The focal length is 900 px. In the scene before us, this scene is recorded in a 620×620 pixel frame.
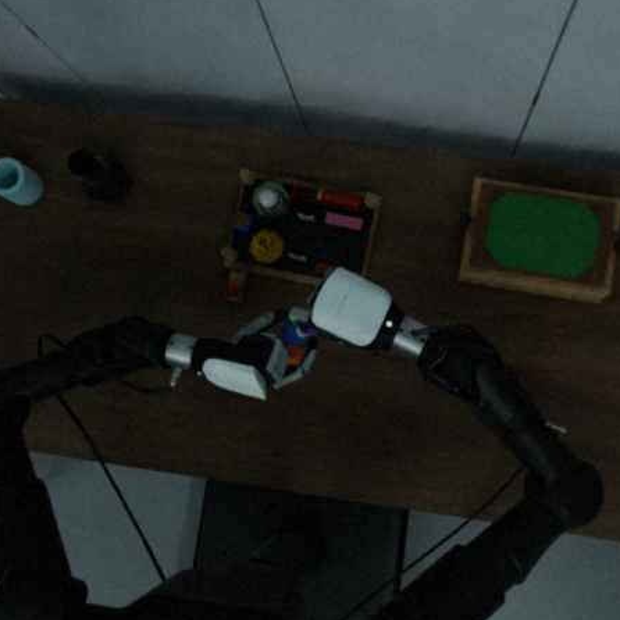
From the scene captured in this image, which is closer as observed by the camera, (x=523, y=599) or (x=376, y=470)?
(x=376, y=470)

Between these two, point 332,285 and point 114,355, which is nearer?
point 332,285

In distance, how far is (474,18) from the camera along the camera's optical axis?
109.4 cm

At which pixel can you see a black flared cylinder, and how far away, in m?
(103, 173), 1.461 m

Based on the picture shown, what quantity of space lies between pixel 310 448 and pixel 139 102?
0.753 metres

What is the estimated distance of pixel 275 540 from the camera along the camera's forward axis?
67.19 inches

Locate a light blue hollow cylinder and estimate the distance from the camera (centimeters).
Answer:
(27, 186), 150.5 centimeters

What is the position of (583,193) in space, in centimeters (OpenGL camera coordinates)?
(42.9, 18.2, -138.9)

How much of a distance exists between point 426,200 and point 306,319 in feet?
1.373

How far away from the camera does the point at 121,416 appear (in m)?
1.508

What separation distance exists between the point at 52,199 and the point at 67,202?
28mm

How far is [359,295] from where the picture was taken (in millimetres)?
1151

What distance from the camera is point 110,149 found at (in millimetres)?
1557

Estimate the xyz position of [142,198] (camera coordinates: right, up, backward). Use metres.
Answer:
(-0.286, 0.192, -1.542)

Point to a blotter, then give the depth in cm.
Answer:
(527,225), 138.8 cm

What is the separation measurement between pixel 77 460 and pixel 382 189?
119.4cm

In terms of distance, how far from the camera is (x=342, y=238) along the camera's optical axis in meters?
1.483

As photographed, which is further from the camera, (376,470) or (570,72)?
(376,470)

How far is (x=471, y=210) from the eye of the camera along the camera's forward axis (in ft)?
4.612

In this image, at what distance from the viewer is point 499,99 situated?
1.352 m
